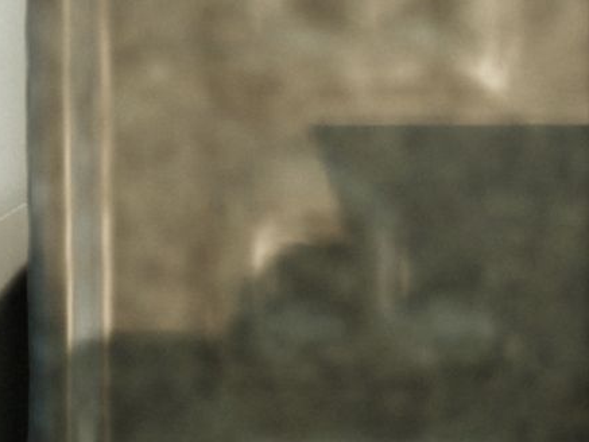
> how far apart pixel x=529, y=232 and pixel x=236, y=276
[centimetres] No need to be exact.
2 centimetres
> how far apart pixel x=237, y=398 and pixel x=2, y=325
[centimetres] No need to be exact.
2 centimetres
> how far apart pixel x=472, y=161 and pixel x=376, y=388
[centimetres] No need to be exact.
2 centimetres
